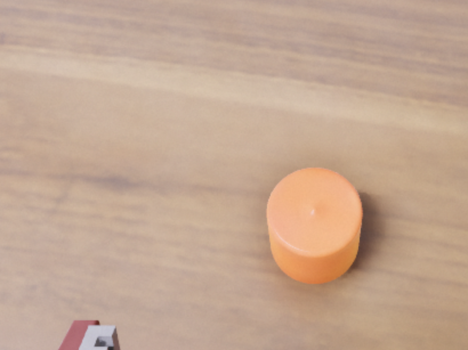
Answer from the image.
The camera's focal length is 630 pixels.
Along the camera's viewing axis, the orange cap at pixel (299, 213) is 17.4 cm out.
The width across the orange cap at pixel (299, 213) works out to 2.5 cm.
